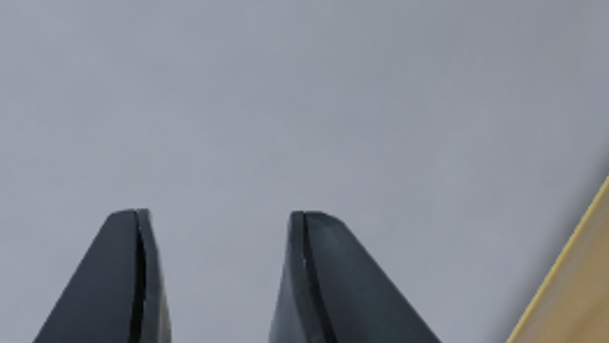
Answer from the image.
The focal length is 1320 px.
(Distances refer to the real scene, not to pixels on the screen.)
The vector from the point at (105, 249) to the point at (348, 337) has a length of 2.2 centimeters.
The depth of the point at (348, 337) is 8.5 centimeters.
The point at (288, 276) and the point at (431, 339) are 1.4 centimeters apart.
The vector from the point at (119, 288) to the point at (149, 239) has a length of 0.9 centimeters.
The point at (119, 288) has a depth from the camera of 8.9 centimeters.
